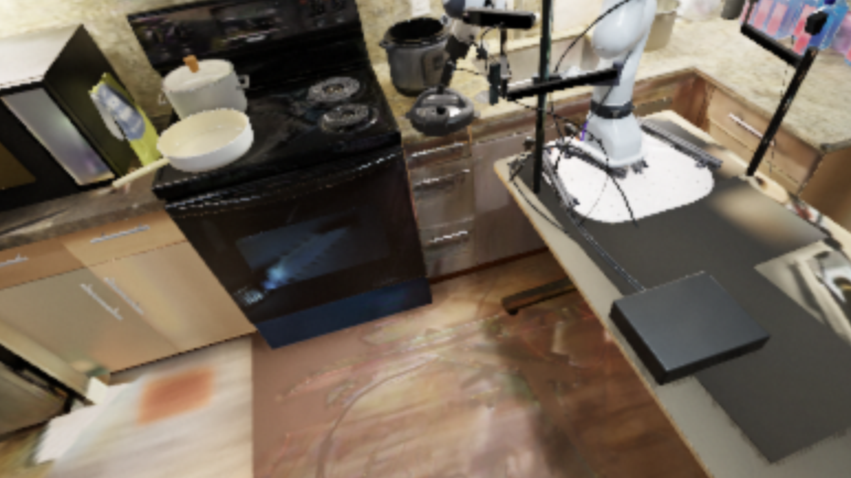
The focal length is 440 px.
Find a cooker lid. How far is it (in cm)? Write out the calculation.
Location: (431, 120)
Opposite edges: (417, 131), (463, 95)
Size in pixels = sqrt((463 - 417)**2 + (131 - 95)**2) = 58 px
Actual size ~ 19.0 cm
Distance from the camera = focal length * actual size / size in pixels = 440 * 19.0 / 58 = 144.1 cm
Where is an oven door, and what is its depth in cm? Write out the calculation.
Location: (336, 203)
Opposite edges: (207, 264), (414, 212)
Size in pixels = sqrt((414 - 207)**2 + (264 - 212)**2) = 213 px
Actual size ~ 74.6 cm
Distance from the camera = focal length * actual size / size in pixels = 440 * 74.6 / 213 = 154.1 cm
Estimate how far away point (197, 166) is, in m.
1.283
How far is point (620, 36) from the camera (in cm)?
107.0
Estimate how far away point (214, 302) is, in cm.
178.0
